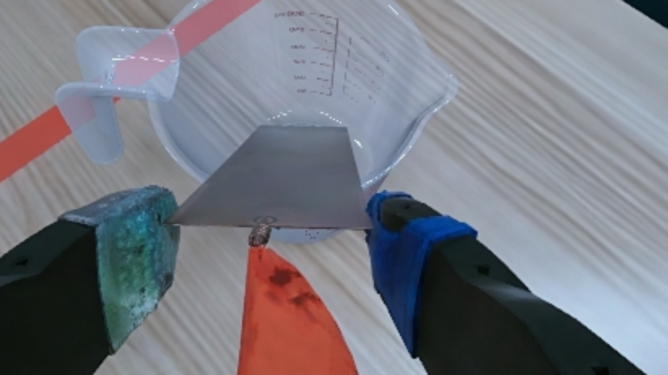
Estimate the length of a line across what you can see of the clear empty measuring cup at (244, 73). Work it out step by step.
Physical size: about 13.7 cm
Endpoints: (76, 52), (451, 99)
Apparent size = sqrt((451 - 76)^2 + (99 - 52)^2) = 378 px
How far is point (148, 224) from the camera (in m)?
0.10
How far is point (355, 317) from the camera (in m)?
0.22
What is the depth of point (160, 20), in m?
0.28
